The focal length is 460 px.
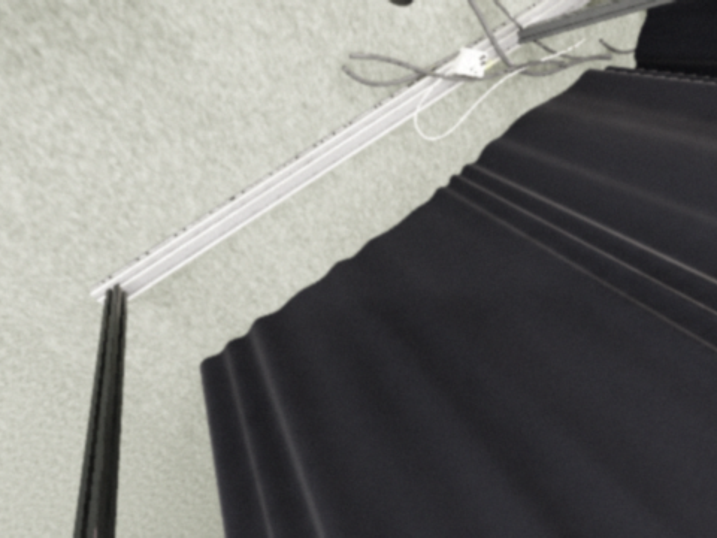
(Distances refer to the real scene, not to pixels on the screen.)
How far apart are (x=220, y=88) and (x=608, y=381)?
111.0cm

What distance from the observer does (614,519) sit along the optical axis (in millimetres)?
702

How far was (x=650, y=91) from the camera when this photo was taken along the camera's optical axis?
1327 millimetres

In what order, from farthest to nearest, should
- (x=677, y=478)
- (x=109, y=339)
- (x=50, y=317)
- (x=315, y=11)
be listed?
(x=50, y=317) → (x=315, y=11) → (x=109, y=339) → (x=677, y=478)

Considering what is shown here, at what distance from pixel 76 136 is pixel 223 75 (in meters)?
0.372

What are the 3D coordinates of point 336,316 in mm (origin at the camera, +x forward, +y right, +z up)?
(1371, -63, -141)

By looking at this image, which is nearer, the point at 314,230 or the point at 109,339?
the point at 109,339

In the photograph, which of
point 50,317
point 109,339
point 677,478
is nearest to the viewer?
point 677,478

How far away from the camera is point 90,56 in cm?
104.3

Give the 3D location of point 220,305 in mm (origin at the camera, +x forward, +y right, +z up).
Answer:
(1448, -430, -115)

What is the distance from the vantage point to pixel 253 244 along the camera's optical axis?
139.5 centimetres

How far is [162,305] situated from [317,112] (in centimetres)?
72.3

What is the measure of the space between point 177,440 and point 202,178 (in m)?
0.945

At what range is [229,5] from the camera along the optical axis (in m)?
1.094

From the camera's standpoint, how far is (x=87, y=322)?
131.5 cm

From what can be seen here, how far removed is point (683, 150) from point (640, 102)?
0.323 meters

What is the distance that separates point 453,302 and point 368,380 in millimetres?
296

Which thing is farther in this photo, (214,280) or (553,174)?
(214,280)

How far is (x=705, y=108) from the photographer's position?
46.47 inches

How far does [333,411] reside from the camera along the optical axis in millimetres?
1132

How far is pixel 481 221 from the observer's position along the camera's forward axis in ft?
4.370

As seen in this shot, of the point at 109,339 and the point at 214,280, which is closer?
the point at 109,339

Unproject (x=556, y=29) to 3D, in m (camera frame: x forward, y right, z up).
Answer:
(1.313, 0.580, 0.701)
